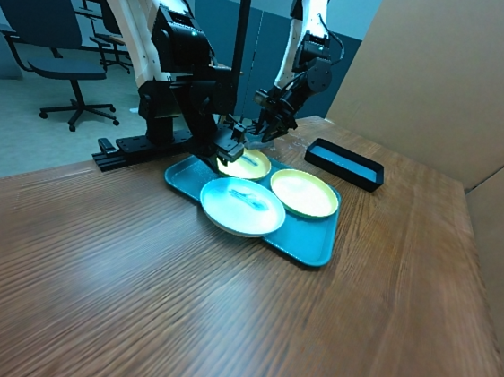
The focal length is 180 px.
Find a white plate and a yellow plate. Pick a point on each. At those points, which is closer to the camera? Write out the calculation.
White plate: at (229, 213), depth ≈ 37.5 cm
Yellow plate: at (297, 200), depth ≈ 48.2 cm
Comparison: 37.5 < 48.2
Closer: white plate
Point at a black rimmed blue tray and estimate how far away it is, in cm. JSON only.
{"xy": [351, 166], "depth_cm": 71.1}
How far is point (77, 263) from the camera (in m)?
0.268
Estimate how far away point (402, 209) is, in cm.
57.2
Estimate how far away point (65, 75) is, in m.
1.508
